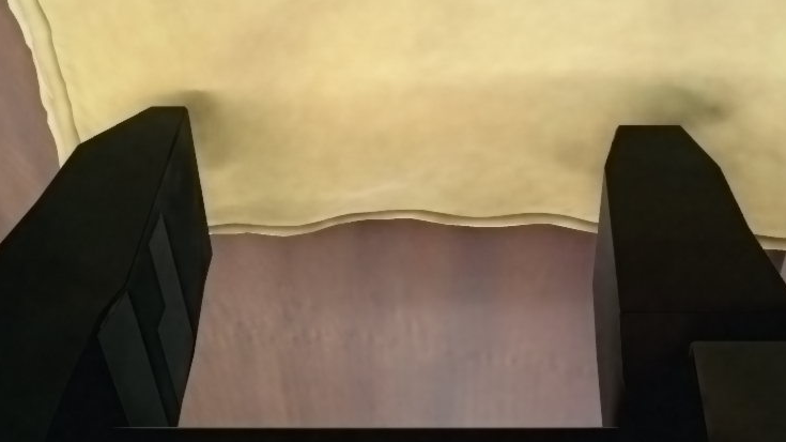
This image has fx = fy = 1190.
The left/right gap between the gripper fingers and the spot at (x=460, y=179) measures 0.7 centimeters right.
The lateral move that lines the hand up with the spot at (x=537, y=218) is 1.8 centimeters right.
